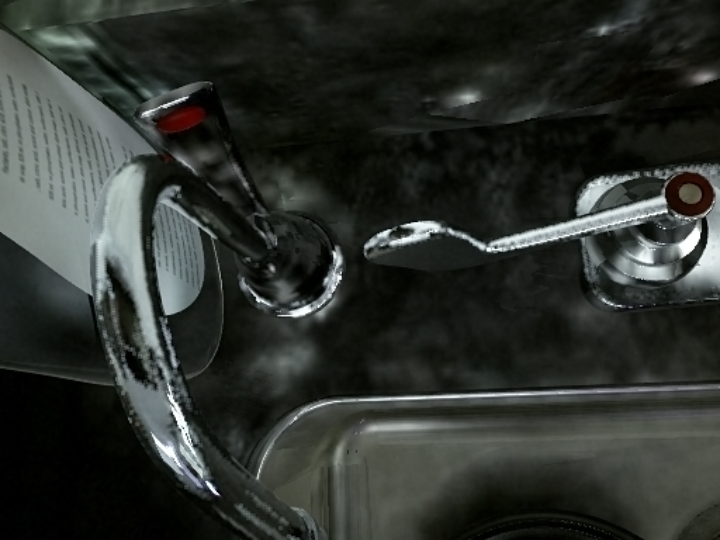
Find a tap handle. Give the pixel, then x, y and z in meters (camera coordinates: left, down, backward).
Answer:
(402,241), at (-0.011, -0.007, -0.152)

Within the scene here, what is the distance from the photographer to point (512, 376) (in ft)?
0.804

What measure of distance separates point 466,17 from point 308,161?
10.9 centimetres

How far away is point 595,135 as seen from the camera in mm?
260

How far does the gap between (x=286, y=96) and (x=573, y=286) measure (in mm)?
139

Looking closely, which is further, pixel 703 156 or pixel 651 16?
pixel 703 156

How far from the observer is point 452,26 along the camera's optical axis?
195mm

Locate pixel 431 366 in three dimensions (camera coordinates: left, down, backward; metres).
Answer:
(-0.030, 0.040, -0.251)

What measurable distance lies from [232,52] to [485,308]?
0.140 m

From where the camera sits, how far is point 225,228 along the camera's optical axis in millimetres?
176

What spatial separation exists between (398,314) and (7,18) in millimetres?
175

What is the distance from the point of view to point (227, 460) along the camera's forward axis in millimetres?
111

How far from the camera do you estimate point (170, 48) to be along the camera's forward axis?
0.202 metres

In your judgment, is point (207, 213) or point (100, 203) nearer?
point (100, 203)

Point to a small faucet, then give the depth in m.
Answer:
[224,191], 0.207 m

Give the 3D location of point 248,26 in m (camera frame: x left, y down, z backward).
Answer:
(0.036, -0.078, -0.191)

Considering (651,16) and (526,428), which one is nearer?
(651,16)

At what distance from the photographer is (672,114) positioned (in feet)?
0.843

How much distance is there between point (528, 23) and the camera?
0.195 metres
